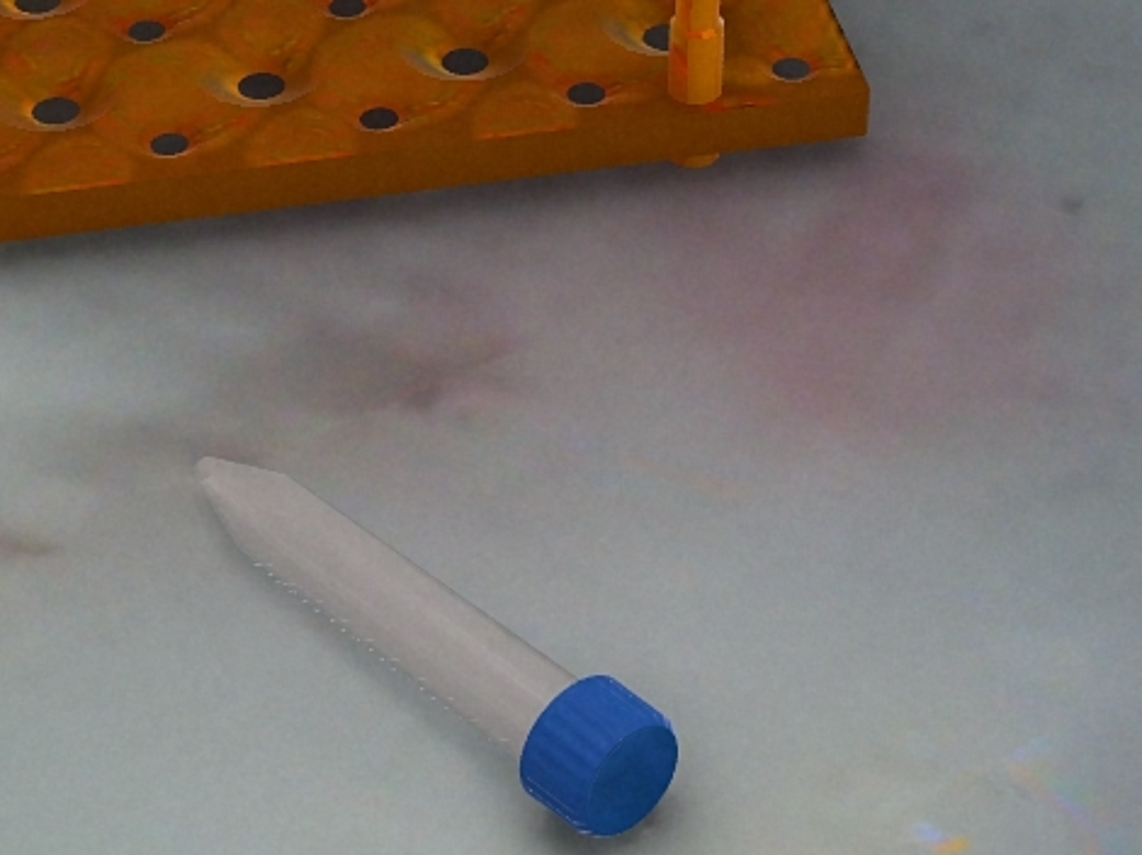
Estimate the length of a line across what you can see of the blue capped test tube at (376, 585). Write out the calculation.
Actual size ≈ 1.5 cm
Edge pixels: (344, 631), (400, 553)
Apparent size = √((400 - 344)² + (631 - 553)²) = 96 px
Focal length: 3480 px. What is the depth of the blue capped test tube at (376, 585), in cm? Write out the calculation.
Depth = focal length × actual size / apparent size = 3480 × 1.5 / 96 = 54.4 cm
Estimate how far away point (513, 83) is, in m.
0.64
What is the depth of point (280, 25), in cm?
65.3
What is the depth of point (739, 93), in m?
0.63
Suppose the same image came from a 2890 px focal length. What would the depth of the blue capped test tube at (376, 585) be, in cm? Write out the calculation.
Depth = focal length × actual size / apparent size = 2890 × 1.5 / 96 = 45.2 cm
